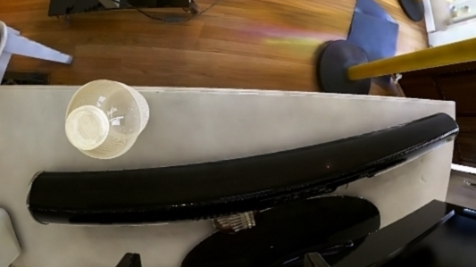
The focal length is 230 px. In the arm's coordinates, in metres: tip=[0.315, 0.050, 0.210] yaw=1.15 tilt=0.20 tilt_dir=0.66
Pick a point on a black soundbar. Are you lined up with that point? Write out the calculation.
Black soundbar: pixel (112, 195)
Where the gripper would land: (198, 183)
Offset right in the image ≈ -0.101 m
Offset up in the image ≈ -0.014 m
Image right, in the arm's axes = (cos(yaw), sin(yaw)) = (cos(1.15), sin(1.15)) = (0.408, 0.913)
Image up, in the arm's axes = (-sin(yaw), cos(yaw)) = (-0.913, 0.408)
Move = offset right × image right + offset up × image up = -0.101 × (0.408, 0.913) + (-0.014) × (-0.913, 0.408) = (-0.028, -0.098) m
Target = tip + move = (0.315, 0.050) + (-0.028, -0.098) = (0.287, -0.048) m
Length of the move = √((-0.028)² + (-0.098)²) = 0.102 m
Lined up (within 0.02 m)? 0.102 ≥ 0.02, so no
